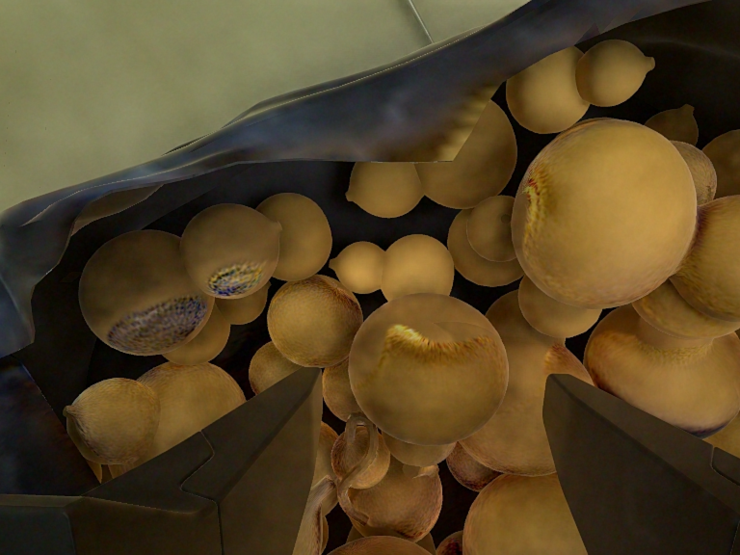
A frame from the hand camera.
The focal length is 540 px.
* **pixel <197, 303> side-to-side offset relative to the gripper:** 5 centimeters to the left
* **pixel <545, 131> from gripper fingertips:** 7 centimeters
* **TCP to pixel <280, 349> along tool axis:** 3 centimeters
